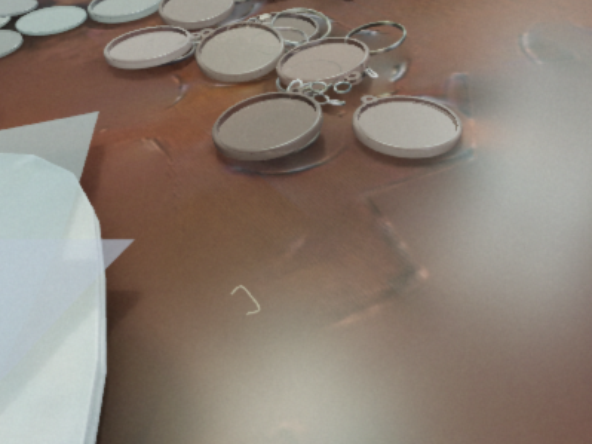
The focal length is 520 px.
does the keychain located at (339, 60) exceed 500 millimeters in distance from the camera
Yes or no? Answer: no
Is the separation between the spot at pixel (24, 383) and the camera under 300 millimeters? Yes or no? Answer: yes
What's the as-the-crow-flies distance from the spot at pixel (100, 406) to the keychain located at (339, 60), in millimeters? Answer: 167
